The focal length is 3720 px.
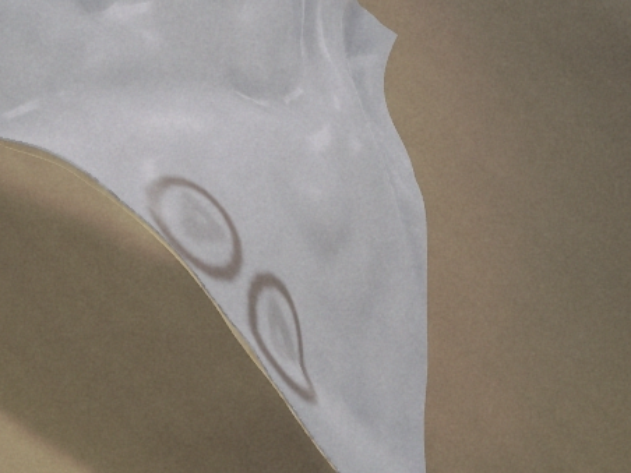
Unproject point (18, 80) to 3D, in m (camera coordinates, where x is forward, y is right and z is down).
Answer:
(0.533, -0.043, -0.022)

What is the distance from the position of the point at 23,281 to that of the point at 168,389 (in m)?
0.03

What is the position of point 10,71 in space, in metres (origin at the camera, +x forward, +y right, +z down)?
(0.532, -0.044, -0.024)

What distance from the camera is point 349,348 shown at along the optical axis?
1.825 feet

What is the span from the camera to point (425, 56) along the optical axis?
75.4cm

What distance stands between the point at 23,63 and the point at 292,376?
0.06 meters

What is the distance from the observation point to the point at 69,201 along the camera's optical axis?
59.3 centimetres

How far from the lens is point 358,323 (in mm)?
559

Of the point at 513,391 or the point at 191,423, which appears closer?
the point at 191,423

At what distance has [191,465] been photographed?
21.44 inches

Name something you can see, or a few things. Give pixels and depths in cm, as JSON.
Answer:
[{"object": "white wrapper", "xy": [231, 120], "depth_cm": 55.7}]

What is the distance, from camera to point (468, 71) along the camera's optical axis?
76.2 cm

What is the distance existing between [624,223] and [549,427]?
0.12 meters

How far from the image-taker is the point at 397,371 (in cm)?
56.2

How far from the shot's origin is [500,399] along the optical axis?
0.63 metres

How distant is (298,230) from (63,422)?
0.05 meters

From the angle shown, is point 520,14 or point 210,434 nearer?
point 210,434
